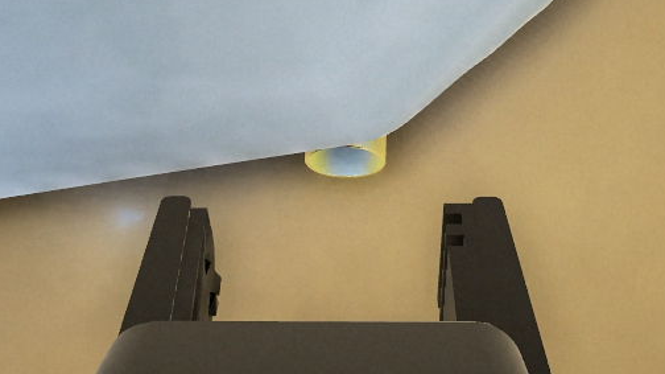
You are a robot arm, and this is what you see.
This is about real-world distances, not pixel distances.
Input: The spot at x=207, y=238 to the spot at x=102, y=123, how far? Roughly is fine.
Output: ~3cm
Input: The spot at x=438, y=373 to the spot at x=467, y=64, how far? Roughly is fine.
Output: ~12cm
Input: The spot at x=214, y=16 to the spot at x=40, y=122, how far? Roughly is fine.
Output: ~3cm
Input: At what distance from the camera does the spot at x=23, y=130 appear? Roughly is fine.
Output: Approximately 16cm.
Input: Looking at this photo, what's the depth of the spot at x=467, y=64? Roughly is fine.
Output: The depth is 17cm.
